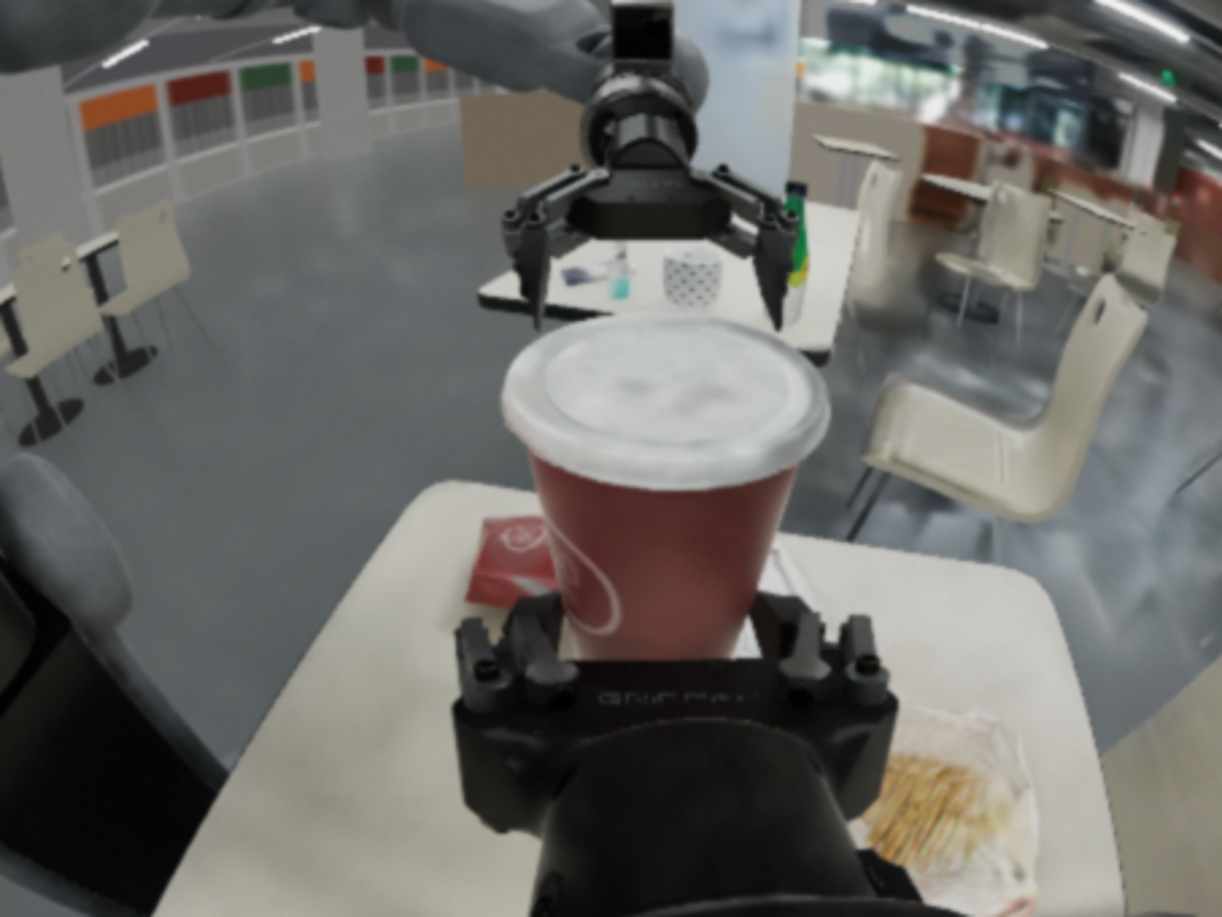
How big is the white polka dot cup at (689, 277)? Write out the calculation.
True span ≈ 8.8 cm
Opposite edges: (663, 277), (722, 277)
Apparent span = 722 − 663 = 59 px
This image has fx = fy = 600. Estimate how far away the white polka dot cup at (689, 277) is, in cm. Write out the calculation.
Distance = focal length × true span / apparent span = 600 × 8.8 / 59 = 89.5 cm
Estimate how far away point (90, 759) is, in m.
0.27
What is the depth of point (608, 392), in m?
0.15
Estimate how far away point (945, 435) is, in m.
1.19
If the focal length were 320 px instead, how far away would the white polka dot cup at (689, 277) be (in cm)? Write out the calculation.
Distance = focal length × true span / apparent span = 320 × 8.8 / 59 = 47.7 cm
